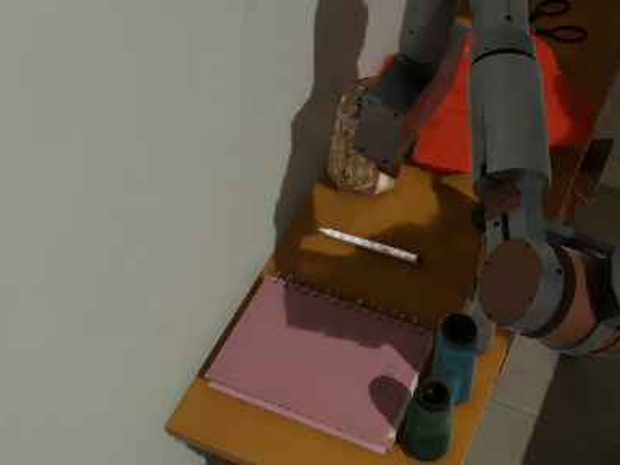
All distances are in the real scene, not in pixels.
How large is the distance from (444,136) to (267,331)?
34.4 centimetres

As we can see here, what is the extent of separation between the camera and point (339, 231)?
1.091 m

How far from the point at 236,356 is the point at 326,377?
0.101 metres

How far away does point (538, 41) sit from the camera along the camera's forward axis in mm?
1244

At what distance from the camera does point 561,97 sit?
114.7 cm

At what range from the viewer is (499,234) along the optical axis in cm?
63.8

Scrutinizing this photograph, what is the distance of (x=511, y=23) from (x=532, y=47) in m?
0.025

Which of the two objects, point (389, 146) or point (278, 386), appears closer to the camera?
point (389, 146)

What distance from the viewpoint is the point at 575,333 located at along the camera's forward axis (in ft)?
2.029

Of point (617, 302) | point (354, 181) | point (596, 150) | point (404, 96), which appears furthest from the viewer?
point (596, 150)

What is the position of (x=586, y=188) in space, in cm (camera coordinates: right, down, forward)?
(37.1, -5.9, 119.0)

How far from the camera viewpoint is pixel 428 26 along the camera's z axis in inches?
31.29

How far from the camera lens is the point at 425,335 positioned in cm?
97.7

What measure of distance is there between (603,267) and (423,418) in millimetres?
278

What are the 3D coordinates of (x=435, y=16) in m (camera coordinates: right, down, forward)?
(0.110, -0.189, 0.785)

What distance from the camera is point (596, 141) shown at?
124.4 centimetres

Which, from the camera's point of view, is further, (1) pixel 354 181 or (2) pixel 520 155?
(1) pixel 354 181
